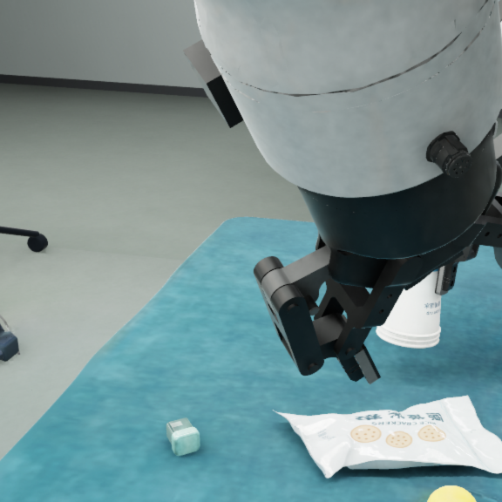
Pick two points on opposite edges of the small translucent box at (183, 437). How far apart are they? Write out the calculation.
Real size: about 3.6 cm
Edges: (178, 419), (188, 453)
Apparent size = sqrt((188 - 178)^2 + (453 - 419)^2) = 35 px
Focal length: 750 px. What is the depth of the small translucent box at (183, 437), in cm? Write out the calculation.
Distance from the camera = focal length * real size / apparent size = 750 * 3.6 / 35 = 77.1 cm
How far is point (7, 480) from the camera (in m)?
0.679
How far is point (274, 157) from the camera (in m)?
0.236
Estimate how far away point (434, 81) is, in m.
0.202
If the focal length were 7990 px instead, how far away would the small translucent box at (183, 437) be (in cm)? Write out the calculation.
Distance from the camera = focal length * real size / apparent size = 7990 * 3.6 / 35 = 821.8 cm
